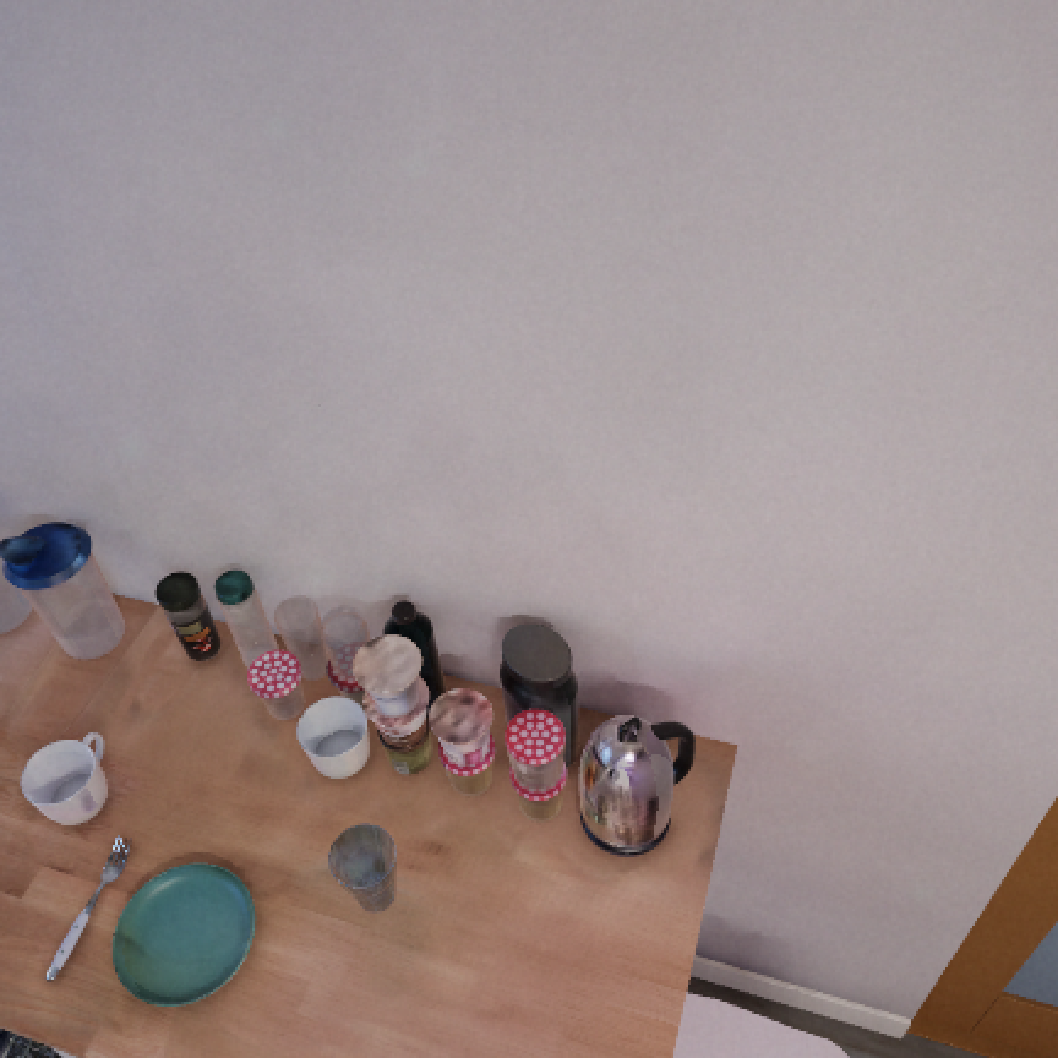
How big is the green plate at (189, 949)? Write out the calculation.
Real size ≈ 18.7 cm
Opposite edges: (112, 934), (254, 934)
Size in pixels = 254 − 112 = 142 px
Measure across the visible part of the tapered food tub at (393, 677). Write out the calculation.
Real size ≈ 11.0 cm
Opposite edges: (386, 634), (386, 717)
Size in pixels = 717 − 634 = 83 px
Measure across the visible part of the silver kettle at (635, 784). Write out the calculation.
Real size ≈ 13.3 cm
Opposite edges: (580, 764), (673, 798)
Size in pixels = √((673 − 580)² + (798 − 764)²) = 99 px
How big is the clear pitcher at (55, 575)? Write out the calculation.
Real size ≈ 23.6 cm
Opposite edges: (34, 526), (90, 658)
Size in pixels = √((90 − 34)² + (658 − 526)²) = 143 px
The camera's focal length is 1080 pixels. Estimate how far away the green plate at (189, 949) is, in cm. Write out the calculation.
Depth = focal length × real size / size in pixels = 1080 × 18.7 / 142 = 142.2 cm
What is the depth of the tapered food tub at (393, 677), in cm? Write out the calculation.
Depth = focal length × real size / size in pixels = 1080 × 11.0 / 83 = 143.1 cm
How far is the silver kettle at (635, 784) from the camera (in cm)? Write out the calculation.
Depth = focal length × real size / size in pixels = 1080 × 13.3 / 99 = 145.1 cm
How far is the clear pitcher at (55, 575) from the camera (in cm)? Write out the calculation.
Depth = focal length × real size / size in pixels = 1080 × 23.6 / 143 = 178.2 cm
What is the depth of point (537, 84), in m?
0.92
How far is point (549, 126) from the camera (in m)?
0.94
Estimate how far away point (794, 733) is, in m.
1.49
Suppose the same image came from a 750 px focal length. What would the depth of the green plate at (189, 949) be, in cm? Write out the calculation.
Depth = focal length × real size / size in pixels = 750 × 18.7 / 142 = 98.8 cm
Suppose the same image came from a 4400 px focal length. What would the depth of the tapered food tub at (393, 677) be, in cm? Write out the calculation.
Depth = focal length × real size / size in pixels = 4400 × 11.0 / 83 = 583.1 cm
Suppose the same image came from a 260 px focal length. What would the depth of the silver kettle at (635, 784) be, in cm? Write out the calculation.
Depth = focal length × real size / size in pixels = 260 × 13.3 / 99 = 34.9 cm
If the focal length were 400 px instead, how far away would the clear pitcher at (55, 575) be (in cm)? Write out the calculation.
Depth = focal length × real size / size in pixels = 400 × 23.6 / 143 = 66.0 cm
